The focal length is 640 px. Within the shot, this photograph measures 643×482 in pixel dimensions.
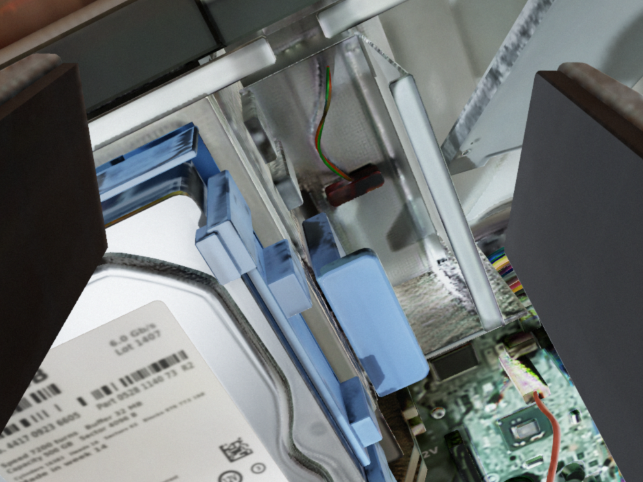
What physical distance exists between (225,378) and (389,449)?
0.088 m

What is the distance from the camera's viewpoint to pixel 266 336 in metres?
0.163

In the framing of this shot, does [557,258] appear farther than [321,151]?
No

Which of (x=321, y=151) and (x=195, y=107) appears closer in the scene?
(x=195, y=107)

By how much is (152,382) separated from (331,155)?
0.379 ft

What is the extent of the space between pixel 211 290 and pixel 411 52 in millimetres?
148

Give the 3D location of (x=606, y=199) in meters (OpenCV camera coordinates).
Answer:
(0.029, -0.004, 0.064)

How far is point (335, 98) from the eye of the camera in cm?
23.1

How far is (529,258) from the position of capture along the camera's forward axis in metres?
0.087

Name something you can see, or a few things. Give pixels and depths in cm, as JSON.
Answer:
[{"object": "orange data cable", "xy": [554, 424], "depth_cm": 27.5}]

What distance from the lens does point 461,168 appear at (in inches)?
8.97

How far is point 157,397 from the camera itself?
163 millimetres

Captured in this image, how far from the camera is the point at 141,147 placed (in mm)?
160

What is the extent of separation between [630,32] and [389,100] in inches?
3.37

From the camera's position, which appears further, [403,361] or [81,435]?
[403,361]

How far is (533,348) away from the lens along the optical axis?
0.312 m

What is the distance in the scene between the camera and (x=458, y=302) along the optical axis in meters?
0.246

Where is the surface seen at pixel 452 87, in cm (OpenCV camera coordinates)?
(5.4, -6.3, 26.3)
